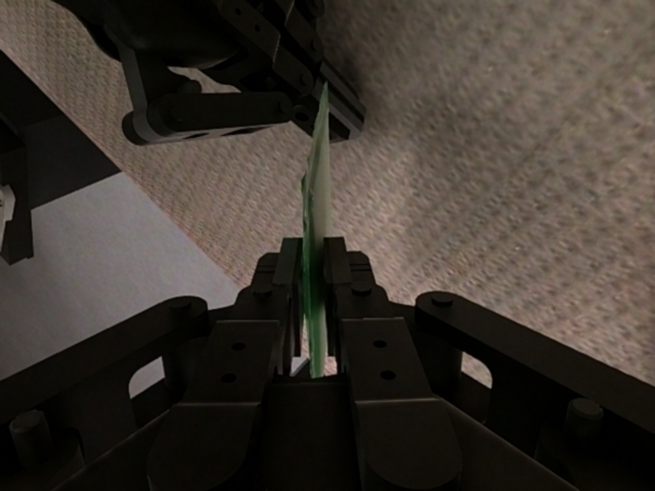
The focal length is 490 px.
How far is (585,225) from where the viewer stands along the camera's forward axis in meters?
0.205

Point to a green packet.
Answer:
(314, 213)

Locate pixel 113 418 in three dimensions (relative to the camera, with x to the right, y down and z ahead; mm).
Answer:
(-41, 33, 93)

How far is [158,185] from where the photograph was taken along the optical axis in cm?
37.6

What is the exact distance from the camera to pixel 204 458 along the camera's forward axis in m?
0.059

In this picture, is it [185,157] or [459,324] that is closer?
[459,324]

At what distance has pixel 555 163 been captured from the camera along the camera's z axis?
0.200 m

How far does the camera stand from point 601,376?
0.085m

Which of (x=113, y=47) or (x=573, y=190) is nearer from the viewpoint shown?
(x=113, y=47)

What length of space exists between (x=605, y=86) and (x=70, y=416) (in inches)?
7.67

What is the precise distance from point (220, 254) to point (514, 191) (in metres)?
0.229

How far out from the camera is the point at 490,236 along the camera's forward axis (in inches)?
9.18

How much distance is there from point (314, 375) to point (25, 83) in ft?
1.696

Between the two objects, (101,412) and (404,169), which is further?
(404,169)

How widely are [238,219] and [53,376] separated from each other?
0.256 metres

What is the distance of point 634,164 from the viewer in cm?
18.4

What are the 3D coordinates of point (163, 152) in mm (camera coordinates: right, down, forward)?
(-119, -67, 352)

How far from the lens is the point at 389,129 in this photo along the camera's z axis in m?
0.237
